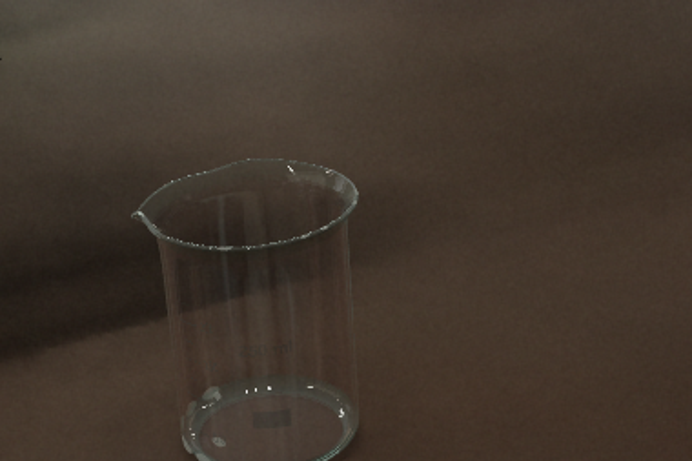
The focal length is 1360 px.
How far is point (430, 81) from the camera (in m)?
0.870
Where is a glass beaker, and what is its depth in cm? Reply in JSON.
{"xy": [284, 237], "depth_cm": 52.2}
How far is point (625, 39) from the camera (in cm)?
89.6
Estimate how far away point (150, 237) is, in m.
0.707
